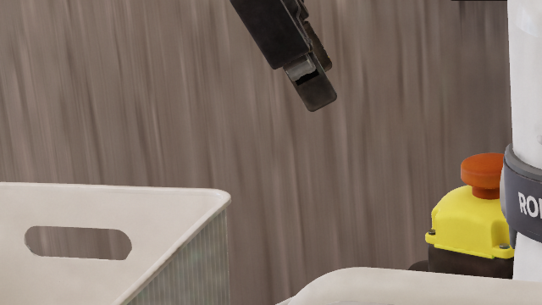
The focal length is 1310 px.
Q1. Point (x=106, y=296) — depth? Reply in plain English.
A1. In camera coordinates, point (x=106, y=296) has a depth of 1.09 m.

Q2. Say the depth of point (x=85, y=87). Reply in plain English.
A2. The distance from the camera to point (x=85, y=87) is 1.45 m.

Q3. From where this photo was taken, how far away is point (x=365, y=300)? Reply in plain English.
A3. Point (x=365, y=300) sits 0.44 m from the camera.

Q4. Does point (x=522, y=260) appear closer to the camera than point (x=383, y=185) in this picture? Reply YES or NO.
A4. YES

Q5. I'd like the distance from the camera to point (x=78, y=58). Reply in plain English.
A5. In this image, the depth of point (x=78, y=58) is roughly 1.44 m.

